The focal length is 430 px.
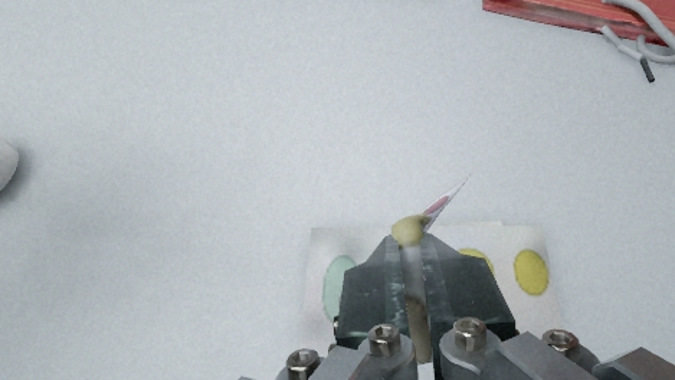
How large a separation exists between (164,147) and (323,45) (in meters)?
0.14

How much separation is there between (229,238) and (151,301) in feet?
0.18

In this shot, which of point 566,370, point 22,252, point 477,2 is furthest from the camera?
point 477,2

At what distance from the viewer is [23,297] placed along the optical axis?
0.28m

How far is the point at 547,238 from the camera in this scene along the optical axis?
243mm

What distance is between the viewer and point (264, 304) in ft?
0.82

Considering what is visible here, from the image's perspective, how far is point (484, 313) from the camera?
80mm

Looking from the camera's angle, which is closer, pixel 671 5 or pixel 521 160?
pixel 521 160

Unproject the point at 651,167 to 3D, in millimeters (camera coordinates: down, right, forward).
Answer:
(-14, 194, 254)

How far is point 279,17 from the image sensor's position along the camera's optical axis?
37.3cm

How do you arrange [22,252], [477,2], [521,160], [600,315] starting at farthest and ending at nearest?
[477,2] → [22,252] → [521,160] → [600,315]

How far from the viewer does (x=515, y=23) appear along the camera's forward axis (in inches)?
13.00

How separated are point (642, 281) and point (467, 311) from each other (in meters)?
0.20

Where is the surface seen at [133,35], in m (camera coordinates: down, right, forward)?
(-0.137, -0.180, 0.388)

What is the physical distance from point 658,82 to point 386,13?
21.0cm

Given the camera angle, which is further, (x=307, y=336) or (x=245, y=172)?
(x=245, y=172)

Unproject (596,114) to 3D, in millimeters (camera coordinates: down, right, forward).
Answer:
(-51, 175, 279)

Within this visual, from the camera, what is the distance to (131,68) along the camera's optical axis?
0.37 meters

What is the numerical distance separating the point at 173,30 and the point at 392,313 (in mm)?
375

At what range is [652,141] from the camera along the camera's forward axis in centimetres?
26.3

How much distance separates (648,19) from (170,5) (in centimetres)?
39.5

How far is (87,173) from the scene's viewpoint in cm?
31.7

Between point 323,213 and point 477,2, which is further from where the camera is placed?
point 477,2
